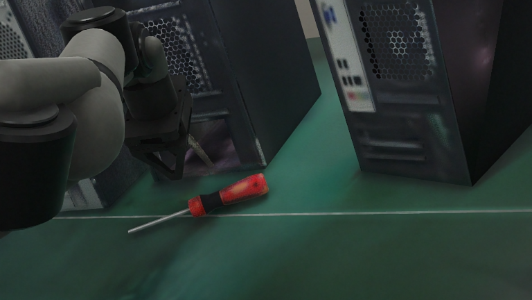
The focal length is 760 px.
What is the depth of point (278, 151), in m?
1.11
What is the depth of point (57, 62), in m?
0.49
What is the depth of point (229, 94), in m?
1.03
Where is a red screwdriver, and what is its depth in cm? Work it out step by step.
Position in the image: (241, 187)
Edge pixels: (128, 230), (265, 182)
Span in pixels = sqrt((265 - 128)^2 + (230 - 182)^2) = 145 px
Physical span ≈ 19.2 cm
Distance = focal length * physical span / span in pixels = 760 * 19.2 / 145 = 100.6 cm
